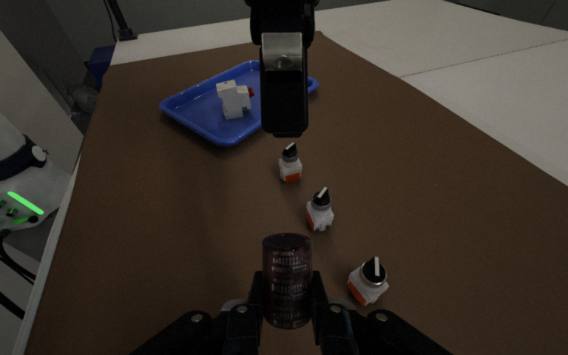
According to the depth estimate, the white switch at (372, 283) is 0.26 meters from the camera.
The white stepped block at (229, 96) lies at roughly 0.54 meters from the camera.
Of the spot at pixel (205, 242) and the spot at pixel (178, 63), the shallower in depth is the spot at pixel (205, 242).
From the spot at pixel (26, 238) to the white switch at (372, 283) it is 0.77 meters.
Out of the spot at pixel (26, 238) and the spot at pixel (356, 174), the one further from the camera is the spot at pixel (26, 238).
